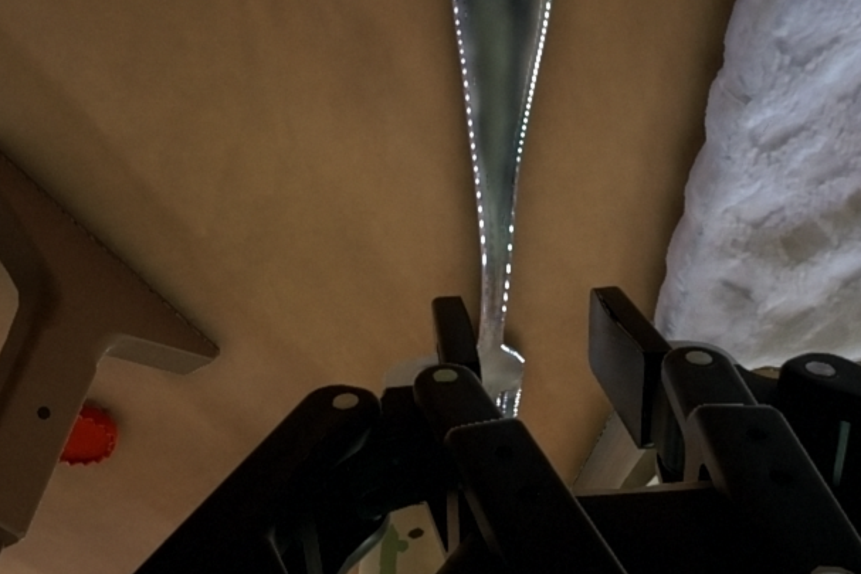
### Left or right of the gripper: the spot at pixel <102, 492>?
Left

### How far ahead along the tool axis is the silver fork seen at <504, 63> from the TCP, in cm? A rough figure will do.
3 centimeters

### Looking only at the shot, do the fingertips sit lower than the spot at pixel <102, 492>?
No

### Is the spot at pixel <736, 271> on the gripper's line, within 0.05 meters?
No

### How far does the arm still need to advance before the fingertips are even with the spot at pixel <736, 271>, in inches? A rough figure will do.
1 inch

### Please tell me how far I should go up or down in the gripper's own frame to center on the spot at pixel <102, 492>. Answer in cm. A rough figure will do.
12 centimeters down

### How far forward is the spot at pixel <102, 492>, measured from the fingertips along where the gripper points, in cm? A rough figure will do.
9 centimeters

